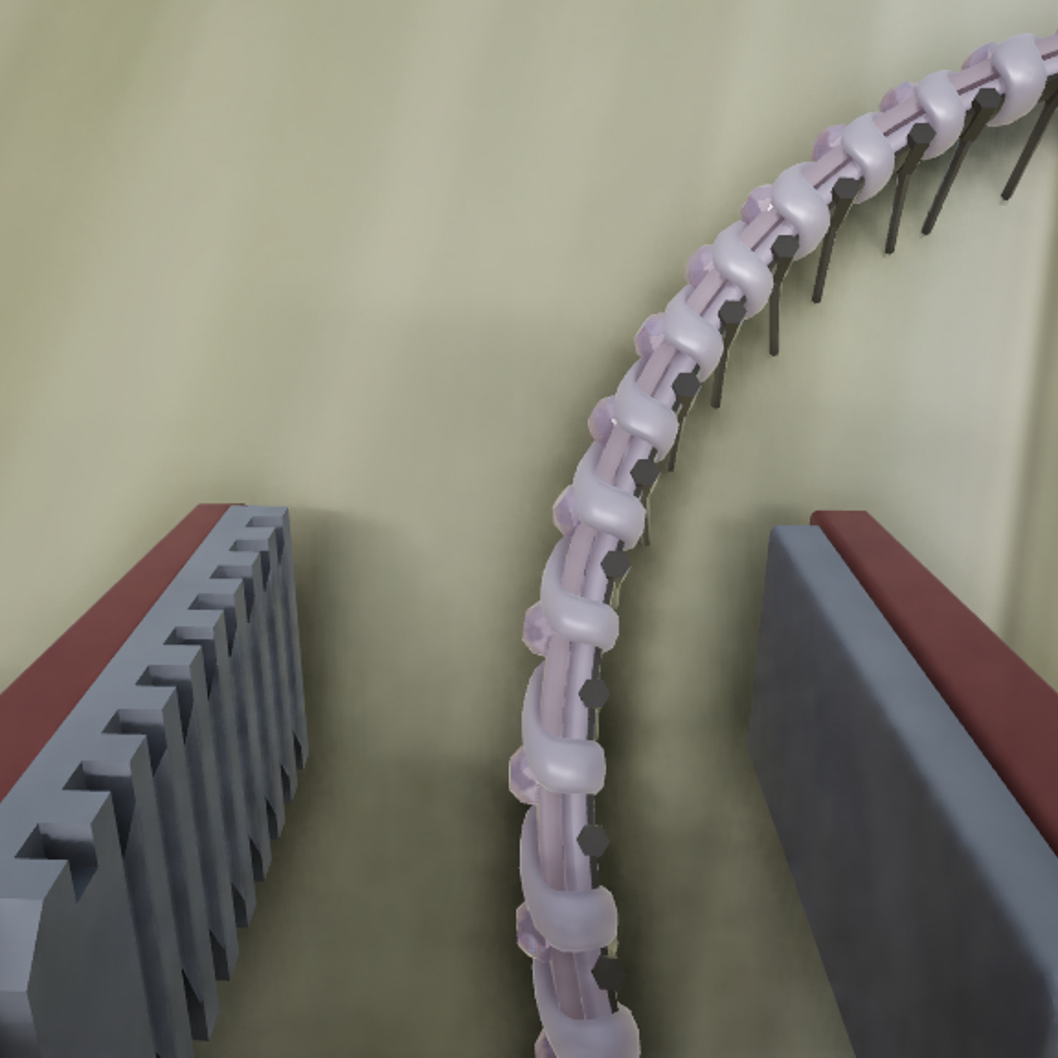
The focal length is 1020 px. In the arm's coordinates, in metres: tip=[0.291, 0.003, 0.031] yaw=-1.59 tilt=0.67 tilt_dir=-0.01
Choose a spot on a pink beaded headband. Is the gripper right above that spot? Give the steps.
Pink beaded headband: pixel (748, 252)
Where the gripper would land: (525, 659)
Error right in the image ~ 0.016 m
Error up in the image ~ 0.027 m
Image right, in the arm's axes = (cos(yaw), sin(yaw)) = (cos(-1.59), sin(-1.59)) = (-0.019, -1.000)
Image up, in the arm's axes = (-sin(yaw), cos(yaw)) = (1.000, -0.019)
Move = error right * image right + error up * image up = 0.016 * (-0.019, -1.000) + 0.027 * (1.000, -0.019) = (0.027, -0.017) m
New position = tip + move = (0.291, 0.003) + (0.027, -0.017) = (0.318, -0.014) m
Distance to move = sqrt(0.027**2 + (-0.017)**2) = 0.032 m
Lined up (within 0.02 m)? 0.032 >= 0.02, so no
